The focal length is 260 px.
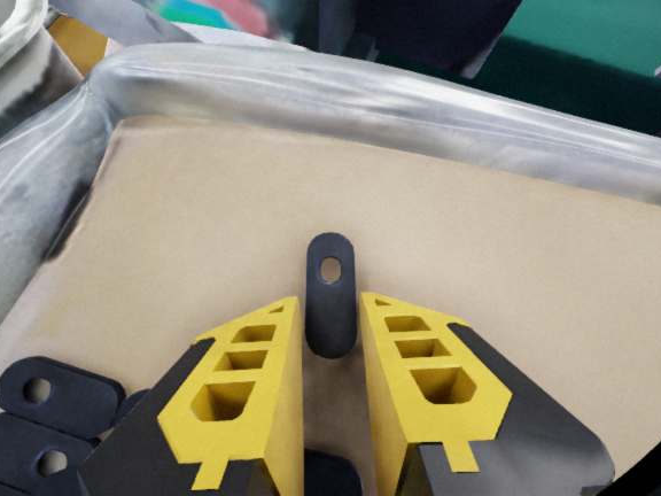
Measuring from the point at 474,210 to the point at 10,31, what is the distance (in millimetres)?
224

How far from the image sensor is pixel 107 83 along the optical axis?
12.4 cm

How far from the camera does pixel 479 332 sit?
11.8cm

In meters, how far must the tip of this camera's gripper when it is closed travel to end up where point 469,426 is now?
0.064

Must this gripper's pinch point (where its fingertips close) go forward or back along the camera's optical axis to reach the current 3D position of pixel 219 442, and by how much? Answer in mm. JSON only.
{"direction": "back", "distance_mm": 61}

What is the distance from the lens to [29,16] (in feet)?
0.360

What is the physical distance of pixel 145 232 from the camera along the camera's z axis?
0.123m

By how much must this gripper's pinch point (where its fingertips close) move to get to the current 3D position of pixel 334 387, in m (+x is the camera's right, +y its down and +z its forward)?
(0.002, 0.037, 0.009)

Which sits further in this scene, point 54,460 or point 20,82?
point 20,82

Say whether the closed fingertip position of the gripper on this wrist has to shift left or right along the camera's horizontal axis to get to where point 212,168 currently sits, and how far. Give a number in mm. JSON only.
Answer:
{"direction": "left", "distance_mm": 61}

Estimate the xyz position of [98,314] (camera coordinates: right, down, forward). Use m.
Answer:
(-0.102, 0.029, 0.111)

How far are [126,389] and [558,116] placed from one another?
0.783ft

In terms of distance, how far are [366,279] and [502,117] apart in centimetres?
10.8

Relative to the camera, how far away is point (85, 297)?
0.113m

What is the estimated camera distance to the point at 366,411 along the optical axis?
0.350ft

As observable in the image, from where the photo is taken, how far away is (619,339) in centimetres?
12.0

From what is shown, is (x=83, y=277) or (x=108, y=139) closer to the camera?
(x=83, y=277)

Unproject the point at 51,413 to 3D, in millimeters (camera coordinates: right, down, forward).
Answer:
(-106, 63, 96)

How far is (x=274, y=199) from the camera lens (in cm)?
13.1

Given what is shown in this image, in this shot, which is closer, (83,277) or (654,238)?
(83,277)

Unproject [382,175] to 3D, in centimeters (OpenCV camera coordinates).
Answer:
(2.7, -3.9, 13.8)

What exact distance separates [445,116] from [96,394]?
0.642 feet

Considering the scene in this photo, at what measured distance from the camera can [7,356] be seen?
105mm

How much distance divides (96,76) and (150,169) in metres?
0.048
